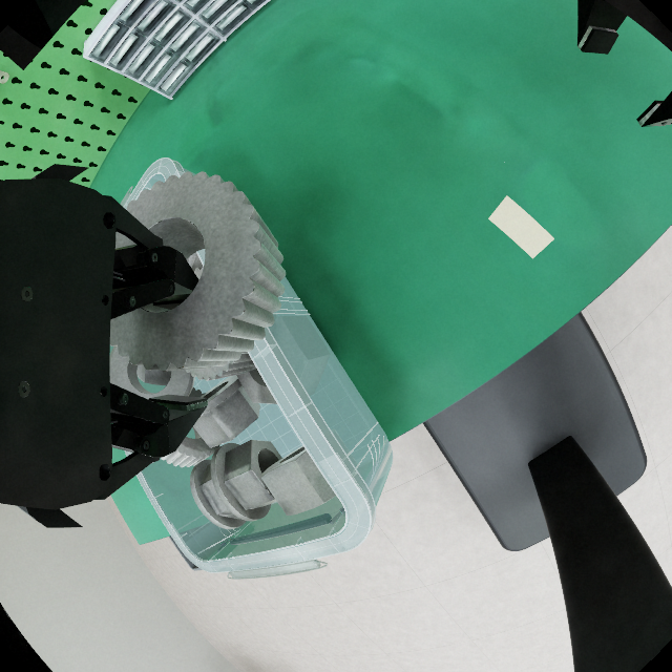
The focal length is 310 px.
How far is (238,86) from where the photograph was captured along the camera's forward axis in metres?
0.37

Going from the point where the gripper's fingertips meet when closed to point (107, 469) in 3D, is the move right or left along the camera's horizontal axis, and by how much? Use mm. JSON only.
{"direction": "right", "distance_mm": 26}

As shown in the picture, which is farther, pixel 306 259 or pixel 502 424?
pixel 502 424

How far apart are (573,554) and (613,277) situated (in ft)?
1.55

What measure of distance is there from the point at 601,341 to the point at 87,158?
1.68 meters

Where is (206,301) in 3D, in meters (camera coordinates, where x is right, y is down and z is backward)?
(-0.059, -0.016, -0.134)

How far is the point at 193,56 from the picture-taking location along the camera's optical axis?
14.74 inches

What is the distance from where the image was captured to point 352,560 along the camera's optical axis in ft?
4.26

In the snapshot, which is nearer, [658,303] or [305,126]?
[305,126]

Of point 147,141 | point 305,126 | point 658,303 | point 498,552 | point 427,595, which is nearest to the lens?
point 305,126

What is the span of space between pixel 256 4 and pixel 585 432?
4.263 feet

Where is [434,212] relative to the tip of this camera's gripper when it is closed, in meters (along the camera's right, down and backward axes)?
(0.181, -0.132, -0.119)

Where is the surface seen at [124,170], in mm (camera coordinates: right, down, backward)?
(-466, -364, -508)

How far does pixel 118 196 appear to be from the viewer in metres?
0.52

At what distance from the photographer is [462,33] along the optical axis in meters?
0.24

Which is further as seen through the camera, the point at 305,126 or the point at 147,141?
the point at 147,141

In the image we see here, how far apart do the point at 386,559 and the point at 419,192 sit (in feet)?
5.07

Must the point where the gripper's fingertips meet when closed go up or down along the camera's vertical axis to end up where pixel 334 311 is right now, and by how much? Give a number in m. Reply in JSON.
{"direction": "up", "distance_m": 0.036}

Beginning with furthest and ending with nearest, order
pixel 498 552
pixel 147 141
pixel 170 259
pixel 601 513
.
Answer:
1. pixel 498 552
2. pixel 147 141
3. pixel 601 513
4. pixel 170 259

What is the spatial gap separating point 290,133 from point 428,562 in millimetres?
1612

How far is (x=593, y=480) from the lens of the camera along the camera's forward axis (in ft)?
1.50

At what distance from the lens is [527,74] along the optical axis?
8.59 inches

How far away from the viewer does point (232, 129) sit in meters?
0.38

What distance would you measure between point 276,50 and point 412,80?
0.25 meters

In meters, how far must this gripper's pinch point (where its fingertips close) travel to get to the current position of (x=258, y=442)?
0.20

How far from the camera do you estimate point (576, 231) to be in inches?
8.90

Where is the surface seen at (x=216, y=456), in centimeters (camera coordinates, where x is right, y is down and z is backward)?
(-13.3, 13.4, -31.4)
